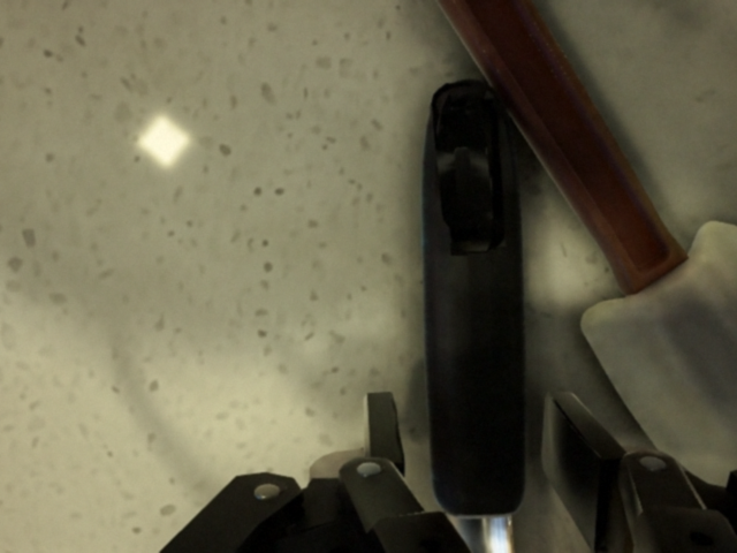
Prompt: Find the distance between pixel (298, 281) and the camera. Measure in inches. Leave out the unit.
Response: 6.9

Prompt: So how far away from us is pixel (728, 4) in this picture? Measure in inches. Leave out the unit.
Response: 6.9

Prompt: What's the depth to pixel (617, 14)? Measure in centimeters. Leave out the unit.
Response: 17.4

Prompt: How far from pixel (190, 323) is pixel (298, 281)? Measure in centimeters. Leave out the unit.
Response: 3.2

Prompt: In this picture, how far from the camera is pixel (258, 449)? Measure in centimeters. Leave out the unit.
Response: 17.8

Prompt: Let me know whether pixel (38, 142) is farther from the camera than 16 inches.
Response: no

